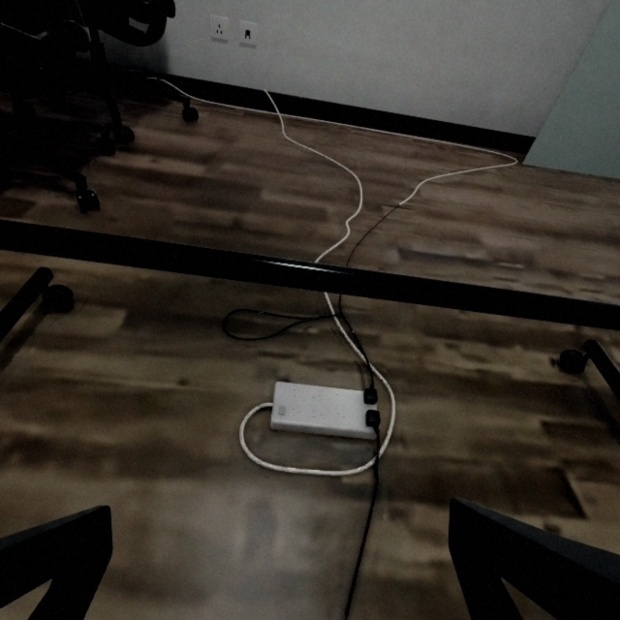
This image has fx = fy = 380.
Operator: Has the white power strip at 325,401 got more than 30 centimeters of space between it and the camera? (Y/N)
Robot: Y.
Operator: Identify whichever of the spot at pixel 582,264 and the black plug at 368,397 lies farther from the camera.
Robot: The spot at pixel 582,264.
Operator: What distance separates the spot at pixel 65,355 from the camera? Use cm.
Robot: Looks like 75.3 centimeters.
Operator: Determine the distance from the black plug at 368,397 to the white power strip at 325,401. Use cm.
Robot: My estimate is 8.2 centimeters.
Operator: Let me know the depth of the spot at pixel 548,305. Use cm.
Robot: Estimated at 43.4 centimeters.
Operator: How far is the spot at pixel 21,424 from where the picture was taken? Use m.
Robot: I'd say 0.643 meters.
